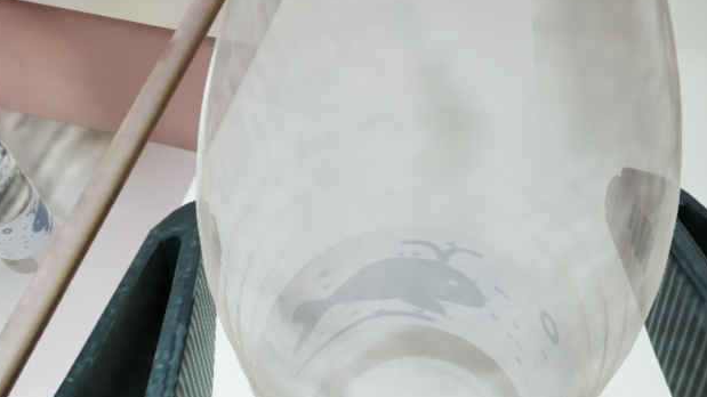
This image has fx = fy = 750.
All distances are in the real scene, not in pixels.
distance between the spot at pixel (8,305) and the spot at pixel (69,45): 26 cm
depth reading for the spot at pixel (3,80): 80 cm
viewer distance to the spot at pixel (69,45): 71 cm
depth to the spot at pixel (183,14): 62 cm
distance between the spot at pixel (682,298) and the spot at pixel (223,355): 19 cm
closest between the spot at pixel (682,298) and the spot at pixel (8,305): the spot at pixel (682,298)
